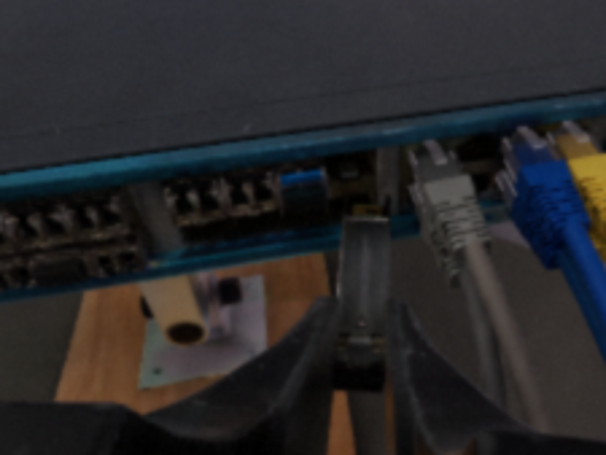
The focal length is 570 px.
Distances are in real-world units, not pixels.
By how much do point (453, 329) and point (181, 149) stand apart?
36.2cm

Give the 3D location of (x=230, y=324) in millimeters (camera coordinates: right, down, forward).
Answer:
(-55, 82, 487)

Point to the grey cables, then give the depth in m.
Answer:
[507,340], 0.126 m

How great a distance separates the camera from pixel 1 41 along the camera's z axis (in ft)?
0.682

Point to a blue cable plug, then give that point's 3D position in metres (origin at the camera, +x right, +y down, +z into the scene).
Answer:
[542, 189], at (0.066, -0.010, 0.146)

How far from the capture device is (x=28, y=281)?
0.171 meters

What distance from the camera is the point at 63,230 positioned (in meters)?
0.160

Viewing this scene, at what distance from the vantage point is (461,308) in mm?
476

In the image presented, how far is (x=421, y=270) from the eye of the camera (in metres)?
0.517

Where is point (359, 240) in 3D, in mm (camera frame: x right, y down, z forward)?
(18, 4, 157)

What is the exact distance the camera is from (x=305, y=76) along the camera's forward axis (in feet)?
0.568

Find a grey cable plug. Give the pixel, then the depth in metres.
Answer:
[432, 165], 0.157 metres

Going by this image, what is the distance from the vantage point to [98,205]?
15.7cm

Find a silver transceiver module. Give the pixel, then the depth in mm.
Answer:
(359, 297), 146 mm

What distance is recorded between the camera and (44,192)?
152 mm
